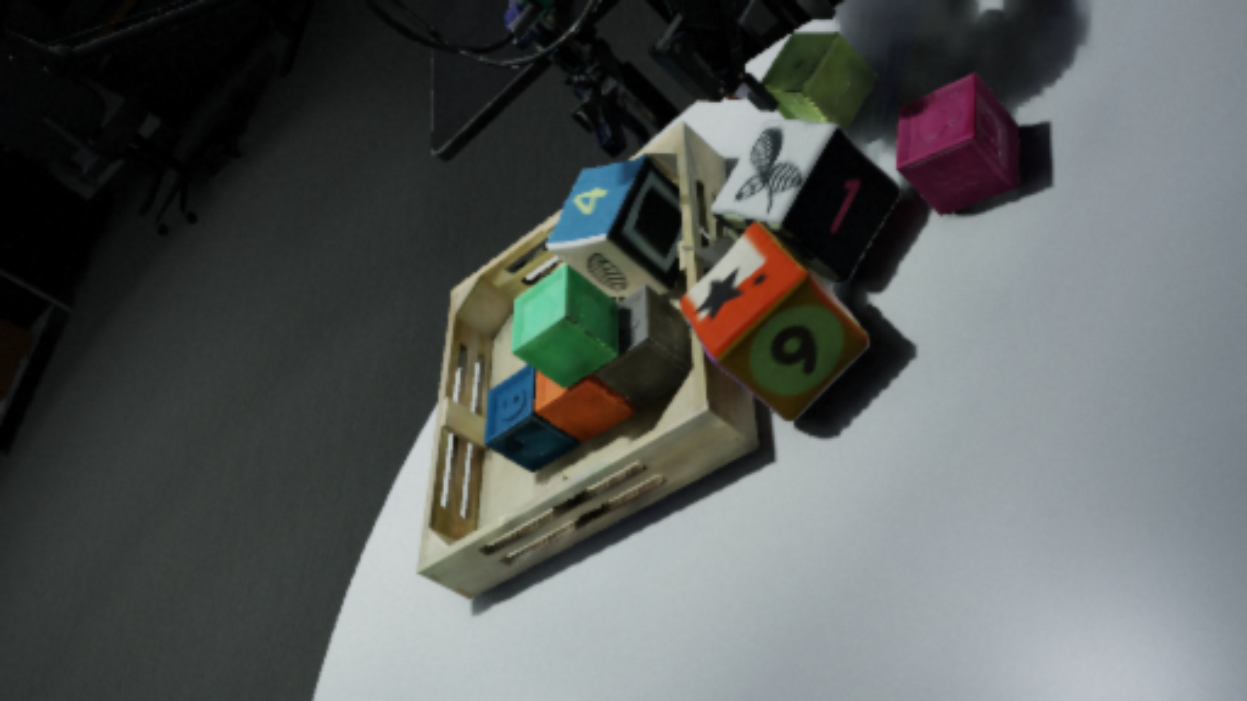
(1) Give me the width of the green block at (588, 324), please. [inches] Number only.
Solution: 3.3
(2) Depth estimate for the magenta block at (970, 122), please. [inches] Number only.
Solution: 25.9
